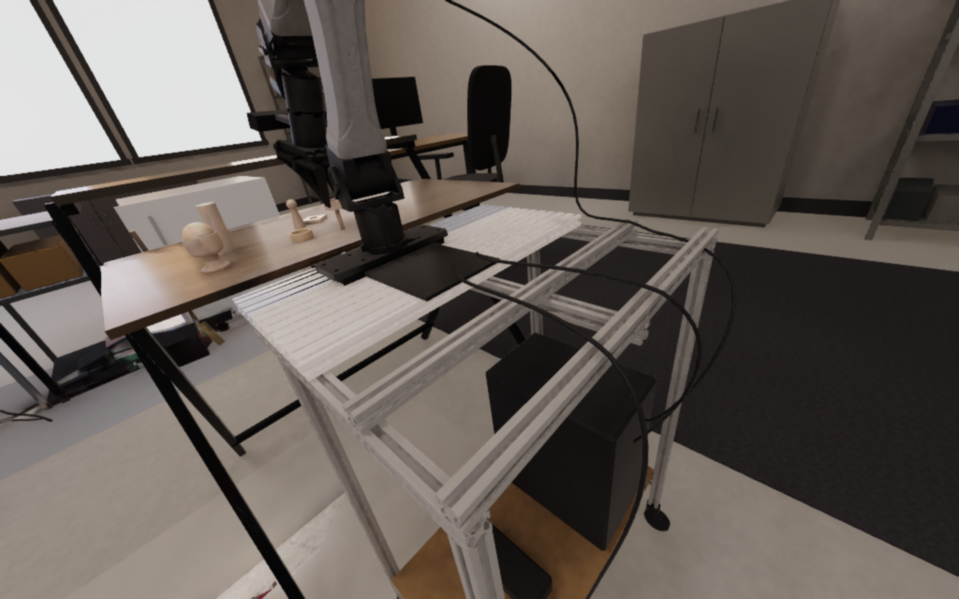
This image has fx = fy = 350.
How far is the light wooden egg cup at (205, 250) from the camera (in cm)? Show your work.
Physical size: about 5.6 cm
Opposite edges: (200, 237), (213, 272)
Size in the image = sqrt((213 - 200)^2 + (272 - 237)^2) = 37 px
Depth = focal length * physical size / size in the image = 350 * 5.6 / 37 = 53.0 cm
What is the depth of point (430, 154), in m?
2.125
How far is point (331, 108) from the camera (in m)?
0.423
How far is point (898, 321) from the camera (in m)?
1.314
